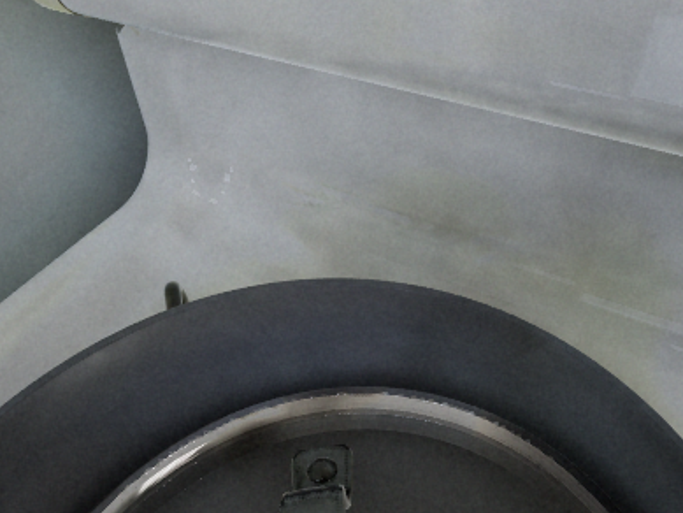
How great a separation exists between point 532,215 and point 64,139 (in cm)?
24.5

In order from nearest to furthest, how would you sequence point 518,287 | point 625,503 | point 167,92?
point 625,503, point 518,287, point 167,92

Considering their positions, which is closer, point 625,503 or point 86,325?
point 625,503

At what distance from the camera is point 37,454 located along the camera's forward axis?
0.690 ft

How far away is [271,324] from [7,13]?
206mm

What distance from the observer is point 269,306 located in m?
0.232

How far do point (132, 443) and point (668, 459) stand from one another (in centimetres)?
15.4

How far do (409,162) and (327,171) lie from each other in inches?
1.91

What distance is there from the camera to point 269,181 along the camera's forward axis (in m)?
0.362

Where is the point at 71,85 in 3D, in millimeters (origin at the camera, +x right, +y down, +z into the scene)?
(-139, -89, 368)

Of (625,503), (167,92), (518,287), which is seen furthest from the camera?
(167,92)

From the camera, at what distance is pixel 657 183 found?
0.249m

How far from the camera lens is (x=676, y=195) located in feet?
0.814

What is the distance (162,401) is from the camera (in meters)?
0.229

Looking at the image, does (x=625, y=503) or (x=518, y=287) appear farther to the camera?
(x=518, y=287)

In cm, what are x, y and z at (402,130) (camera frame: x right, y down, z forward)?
(2.6, -5.4, 29.6)

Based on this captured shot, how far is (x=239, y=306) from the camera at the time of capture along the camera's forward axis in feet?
0.753

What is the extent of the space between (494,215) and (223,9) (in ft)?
0.457

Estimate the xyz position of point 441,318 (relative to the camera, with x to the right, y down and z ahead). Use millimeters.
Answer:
(32, 20, 225)

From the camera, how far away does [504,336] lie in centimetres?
21.6

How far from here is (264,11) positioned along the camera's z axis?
237 millimetres

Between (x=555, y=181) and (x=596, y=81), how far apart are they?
8.4cm
